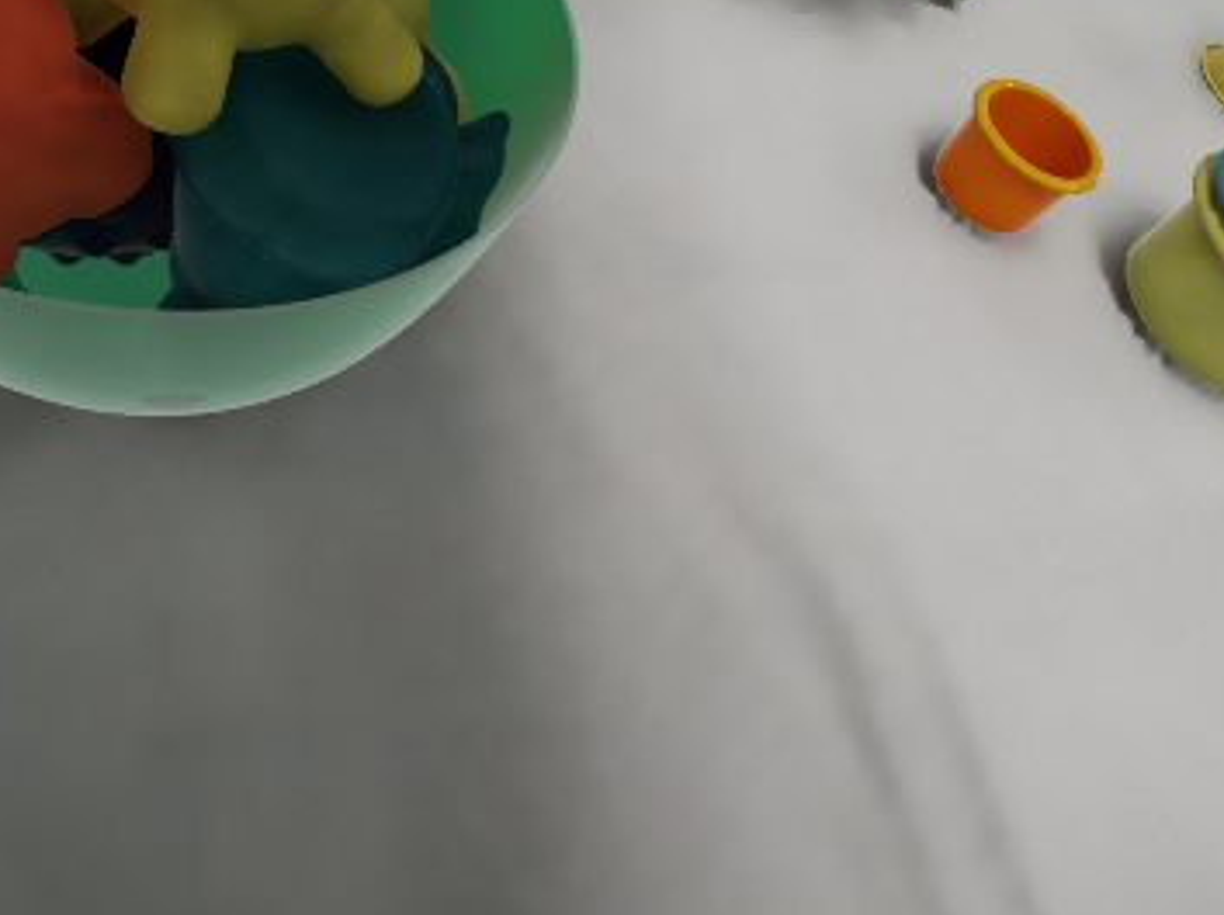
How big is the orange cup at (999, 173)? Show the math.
True span ~ 5.4 cm
Edges: (960, 212), (1067, 106)
Span in the image = sqrt((1067 - 960)**2 + (212 - 106)**2) = 151 px
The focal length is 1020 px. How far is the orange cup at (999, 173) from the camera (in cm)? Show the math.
Depth = focal length * true span / span in the image = 1020 * 5.4 / 151 = 36.5 cm
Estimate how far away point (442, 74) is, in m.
0.189
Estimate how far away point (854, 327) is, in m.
0.310
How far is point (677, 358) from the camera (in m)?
0.280
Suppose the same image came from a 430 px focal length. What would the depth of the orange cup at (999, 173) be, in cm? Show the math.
Depth = focal length * true span / span in the image = 430 * 5.4 / 151 = 15.4 cm
